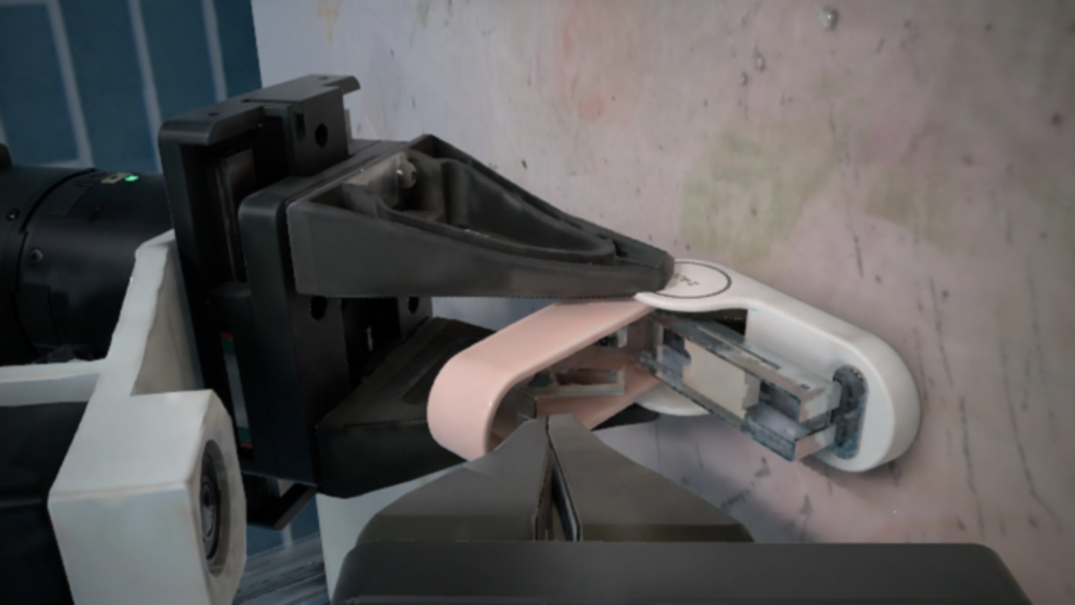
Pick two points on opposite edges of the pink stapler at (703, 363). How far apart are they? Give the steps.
Actual span ≈ 8.5 cm
Opposite edges: (452, 357), (910, 369)
Span in pixels = √((910 − 452)² + (369 − 357)²) = 458 px
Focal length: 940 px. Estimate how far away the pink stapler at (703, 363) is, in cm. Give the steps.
Depth = focal length × actual span / span in pixels = 940 × 8.5 / 458 = 17.4 cm
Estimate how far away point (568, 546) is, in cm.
9.8
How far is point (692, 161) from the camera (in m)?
0.22
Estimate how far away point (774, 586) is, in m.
0.09
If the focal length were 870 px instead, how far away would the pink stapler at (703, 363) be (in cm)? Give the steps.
Depth = focal length × actual span / span in pixels = 870 × 8.5 / 458 = 16.1 cm
